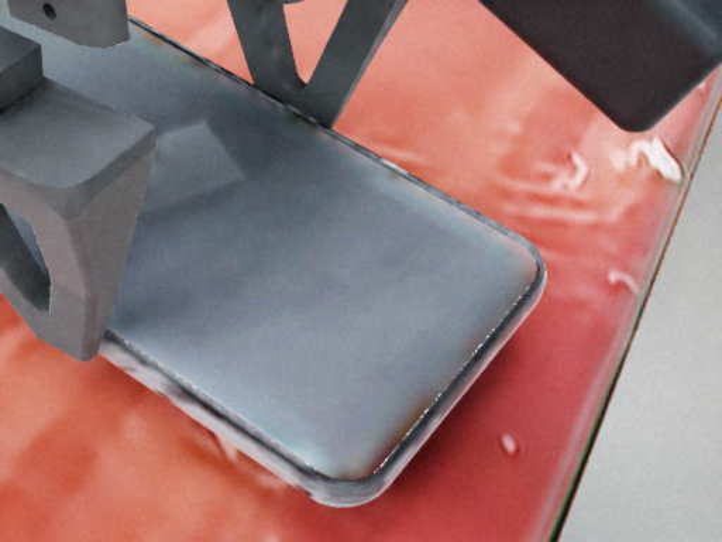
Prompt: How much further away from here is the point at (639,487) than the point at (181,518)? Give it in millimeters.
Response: Approximately 799 millimetres.

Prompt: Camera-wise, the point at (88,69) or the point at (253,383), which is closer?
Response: The point at (253,383).

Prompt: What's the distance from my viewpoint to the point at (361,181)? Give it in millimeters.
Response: Approximately 276 millimetres.

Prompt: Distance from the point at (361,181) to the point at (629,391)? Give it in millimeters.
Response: Approximately 882 millimetres.

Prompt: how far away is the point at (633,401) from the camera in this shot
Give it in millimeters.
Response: Approximately 1104 millimetres.

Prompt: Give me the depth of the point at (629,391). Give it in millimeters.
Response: Approximately 1111 millimetres.

